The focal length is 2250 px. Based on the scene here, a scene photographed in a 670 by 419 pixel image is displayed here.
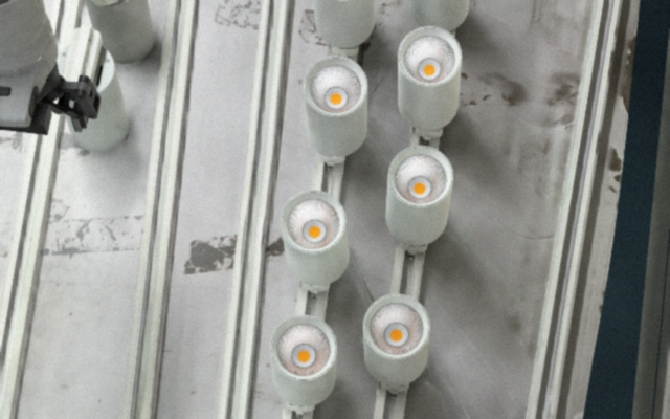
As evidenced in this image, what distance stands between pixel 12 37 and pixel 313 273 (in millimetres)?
565

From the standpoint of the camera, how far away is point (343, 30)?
9.148ft

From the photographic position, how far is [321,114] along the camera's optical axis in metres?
2.64

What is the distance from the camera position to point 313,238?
8.616 feet

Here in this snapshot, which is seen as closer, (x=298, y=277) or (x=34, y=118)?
(x=34, y=118)

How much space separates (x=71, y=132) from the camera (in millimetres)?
2833

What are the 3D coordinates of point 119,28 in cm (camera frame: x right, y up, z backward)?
(-26.8, 22.5, -280.1)

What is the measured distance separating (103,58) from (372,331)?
484 millimetres

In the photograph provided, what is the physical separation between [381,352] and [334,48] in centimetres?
49.3

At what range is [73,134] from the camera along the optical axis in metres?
2.83

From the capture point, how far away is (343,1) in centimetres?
269.4

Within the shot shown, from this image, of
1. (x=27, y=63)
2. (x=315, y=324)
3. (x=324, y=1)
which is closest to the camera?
(x=27, y=63)

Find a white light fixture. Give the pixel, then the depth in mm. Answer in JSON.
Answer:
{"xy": [326, 256], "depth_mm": 2596}

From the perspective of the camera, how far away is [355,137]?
2.74m

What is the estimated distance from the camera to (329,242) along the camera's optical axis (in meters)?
2.60

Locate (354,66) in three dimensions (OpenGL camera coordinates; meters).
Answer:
(0.023, 0.169, -2.656)

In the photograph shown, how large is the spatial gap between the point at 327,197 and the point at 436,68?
0.23m

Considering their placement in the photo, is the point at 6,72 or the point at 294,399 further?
the point at 294,399
